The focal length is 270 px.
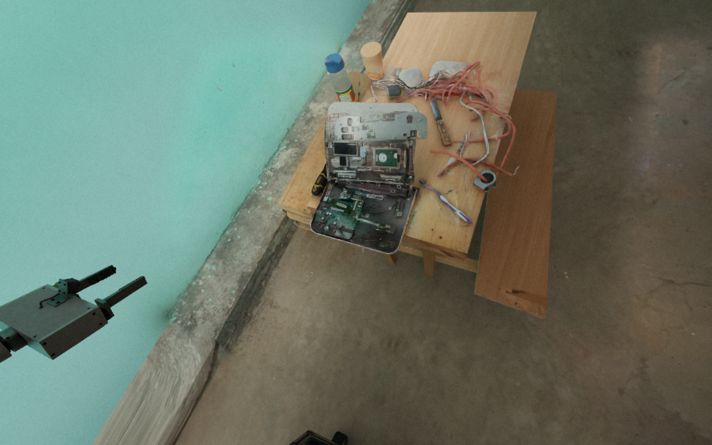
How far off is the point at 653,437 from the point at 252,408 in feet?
5.42

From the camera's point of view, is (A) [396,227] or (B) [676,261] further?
(B) [676,261]

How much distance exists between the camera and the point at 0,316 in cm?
47.4

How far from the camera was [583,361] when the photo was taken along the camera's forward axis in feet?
3.71

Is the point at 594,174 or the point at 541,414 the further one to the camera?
the point at 594,174

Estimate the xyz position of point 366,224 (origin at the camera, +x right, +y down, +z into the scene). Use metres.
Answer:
(0.029, 0.007, 0.781)

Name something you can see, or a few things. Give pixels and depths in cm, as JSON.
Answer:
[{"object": "knife", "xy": [447, 140], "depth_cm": 81.0}, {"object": "silver metal plate", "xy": [394, 127], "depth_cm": 69.9}, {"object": "white rounded slab", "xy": [452, 66], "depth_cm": 90.9}]

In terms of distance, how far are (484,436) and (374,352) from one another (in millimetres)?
538

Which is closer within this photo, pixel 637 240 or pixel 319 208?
pixel 319 208

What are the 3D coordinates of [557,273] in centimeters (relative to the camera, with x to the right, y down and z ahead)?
(93.6, 23.7, 126.9)

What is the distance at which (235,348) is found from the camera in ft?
4.92

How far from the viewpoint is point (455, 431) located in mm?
1142

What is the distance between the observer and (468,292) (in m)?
1.33

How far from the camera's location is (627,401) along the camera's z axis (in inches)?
41.49

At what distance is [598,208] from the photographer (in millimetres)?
1332

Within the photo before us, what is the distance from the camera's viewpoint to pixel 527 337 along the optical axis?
120.5 centimetres

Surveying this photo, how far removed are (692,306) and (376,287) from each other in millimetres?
1303

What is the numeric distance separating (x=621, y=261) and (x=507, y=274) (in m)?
0.72
